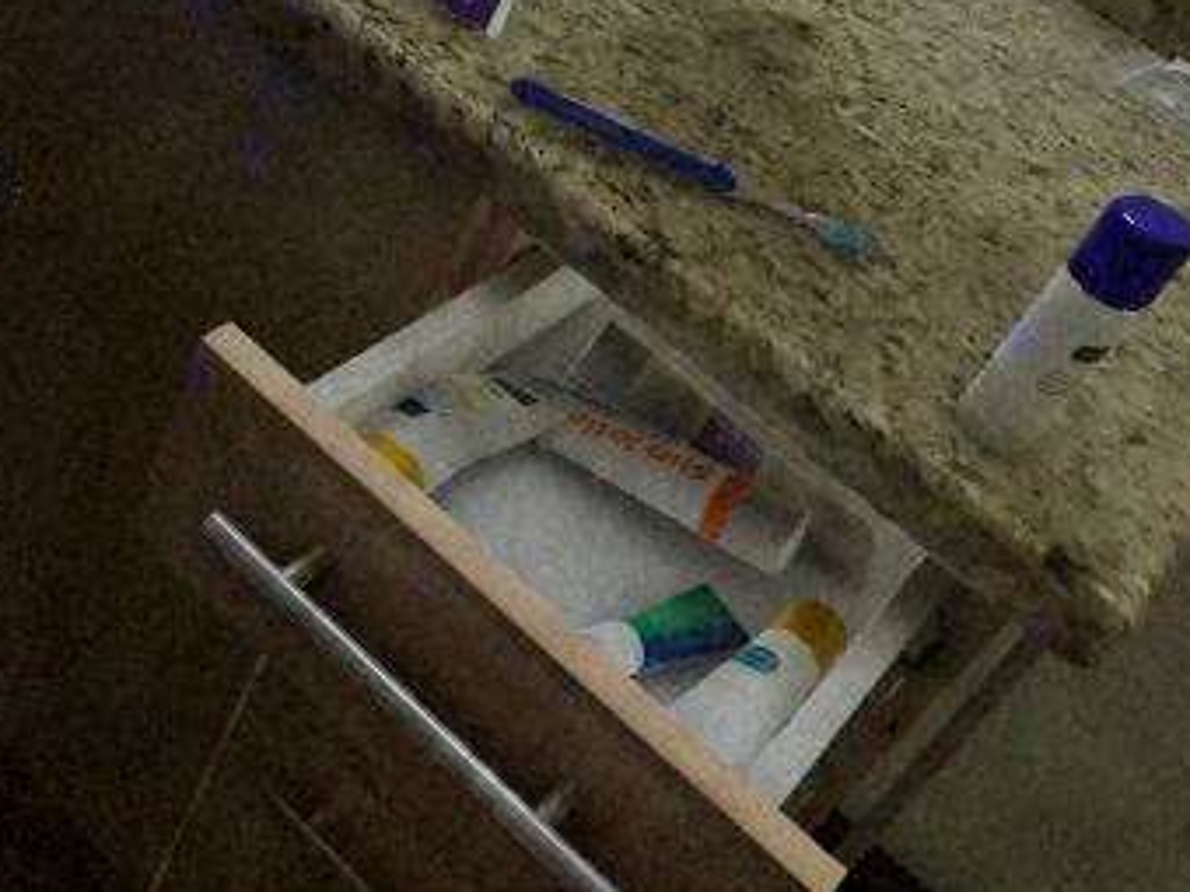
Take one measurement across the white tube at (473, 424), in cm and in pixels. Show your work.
True span ≈ 4.1 cm
Edges: (447, 374), (489, 454)
Span in pixels = √((489 − 447)² + (454 − 374)²) = 90 px
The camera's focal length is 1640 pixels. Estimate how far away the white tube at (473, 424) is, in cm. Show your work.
Distance from the camera = focal length × true span / span in pixels = 1640 × 4.1 / 90 = 74.7 cm
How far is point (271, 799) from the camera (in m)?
1.019
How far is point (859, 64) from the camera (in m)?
0.918
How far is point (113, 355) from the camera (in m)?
1.014
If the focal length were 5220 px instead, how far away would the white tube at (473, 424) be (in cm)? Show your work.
Distance from the camera = focal length × true span / span in pixels = 5220 × 4.1 / 90 = 237.8 cm
